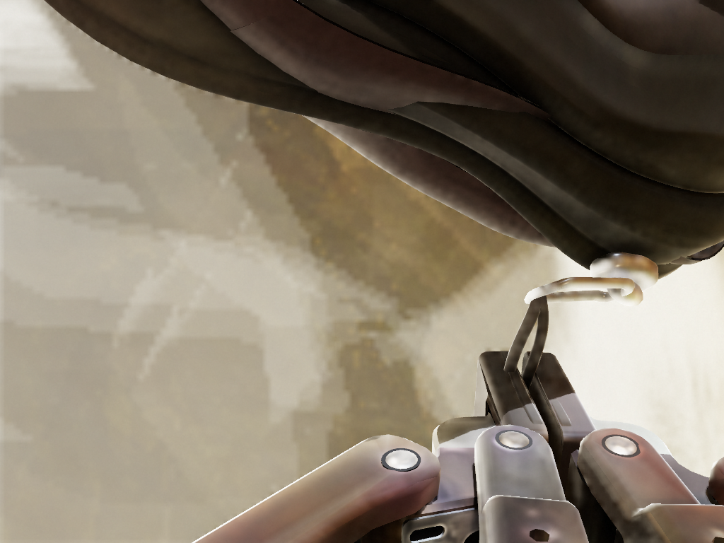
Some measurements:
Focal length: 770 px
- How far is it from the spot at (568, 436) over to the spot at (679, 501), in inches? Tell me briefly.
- 1.0 in or so.
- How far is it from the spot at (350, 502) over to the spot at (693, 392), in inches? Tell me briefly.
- 10.6 in or so.
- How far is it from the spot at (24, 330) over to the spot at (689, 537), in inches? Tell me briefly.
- 5.5 in or so.
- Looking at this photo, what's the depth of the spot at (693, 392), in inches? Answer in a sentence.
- It's roughly 13.0 in from the lens.
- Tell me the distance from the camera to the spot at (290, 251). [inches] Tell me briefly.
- Looks like 9.0 in.
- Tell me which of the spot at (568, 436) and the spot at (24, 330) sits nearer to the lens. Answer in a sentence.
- I'd say the spot at (568, 436).
